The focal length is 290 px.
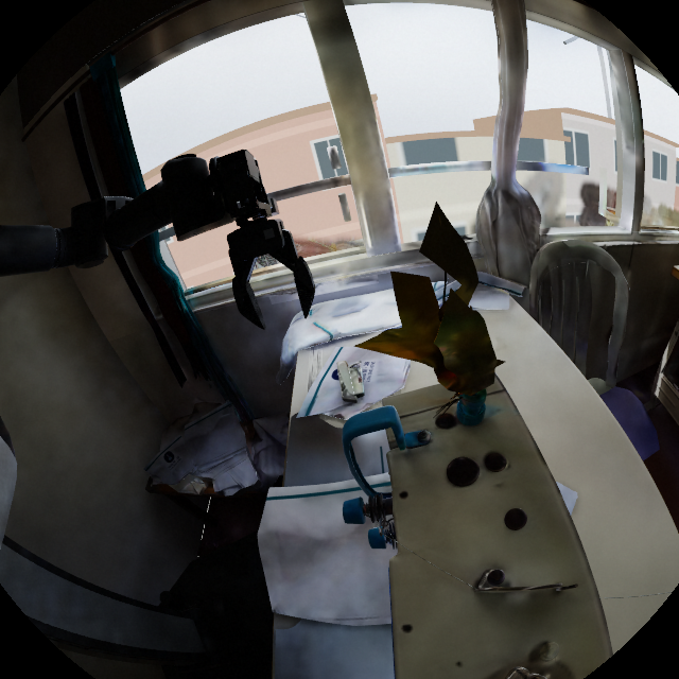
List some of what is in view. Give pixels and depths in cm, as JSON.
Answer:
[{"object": "hanging dark teal fabric", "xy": [220, 375], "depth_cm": 84.8}, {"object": "chair", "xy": [553, 257], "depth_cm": 64.3}]

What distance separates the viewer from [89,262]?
14.99 inches

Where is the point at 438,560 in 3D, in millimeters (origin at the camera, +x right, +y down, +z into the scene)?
(45, 100, 98)

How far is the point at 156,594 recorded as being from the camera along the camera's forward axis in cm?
59.2

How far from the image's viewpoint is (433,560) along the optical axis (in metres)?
0.10

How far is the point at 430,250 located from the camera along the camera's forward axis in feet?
0.36

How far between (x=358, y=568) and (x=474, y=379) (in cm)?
27.9

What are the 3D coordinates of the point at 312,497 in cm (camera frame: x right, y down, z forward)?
(-3.7, 21.5, 35.3)

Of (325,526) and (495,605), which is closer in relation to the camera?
(495,605)

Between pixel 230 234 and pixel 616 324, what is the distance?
3.567ft

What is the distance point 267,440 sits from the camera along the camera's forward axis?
2.764 feet

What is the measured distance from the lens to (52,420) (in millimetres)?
502

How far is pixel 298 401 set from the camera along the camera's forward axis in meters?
0.52

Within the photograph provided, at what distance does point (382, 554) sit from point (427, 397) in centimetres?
23.0

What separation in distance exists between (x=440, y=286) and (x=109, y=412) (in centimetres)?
111.0

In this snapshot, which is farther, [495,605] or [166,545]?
[166,545]

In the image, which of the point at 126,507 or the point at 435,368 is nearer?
the point at 435,368

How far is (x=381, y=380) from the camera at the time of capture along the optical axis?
1.686 feet
